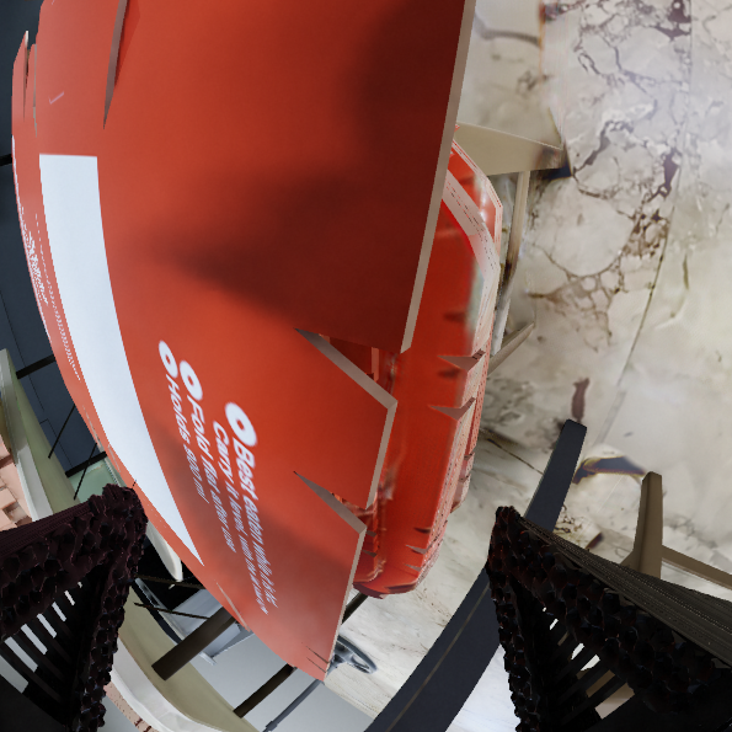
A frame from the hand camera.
Need the closer of the flattened box located at (345, 108) and the stool located at (645, 543) to the camera. Use a full sentence.
Of the flattened box located at (345, 108) and the stool located at (645, 543), nearest the camera position is the flattened box.
Depth check: which is nearer the camera, the spot at (607, 217) or the spot at (22, 95)? Use a full sentence.
Looking at the spot at (607, 217) and the spot at (22, 95), the camera sits closer to the spot at (22, 95).
How much distance lies between the stool located at (645, 543) and the flattened box located at (345, 108), point to point? Give it in cm. Use a full sentence.
The distance of the stool located at (645, 543) from the flattened box located at (345, 108) is about 64.3 cm.
camera distance: the spot at (532, 693) less than the spot at (552, 303)?
yes
closest to cam between the spot at (423, 453) and the spot at (673, 434)? Use a full sentence.
Of the spot at (423, 453) and the spot at (673, 434), the shallower in depth is the spot at (423, 453).
Along the viewing direction, how far away is the spot at (476, 505)? Give it in cm. Use a full sentence.
The spot at (476, 505) sits 83.1 cm from the camera.
What distance separates the spot at (423, 453) from the spot at (607, 217)? Give it in cm. Use a full sentence.
A string stretched from the spot at (423, 453) to the spot at (607, 217) would measure 50.2 cm.
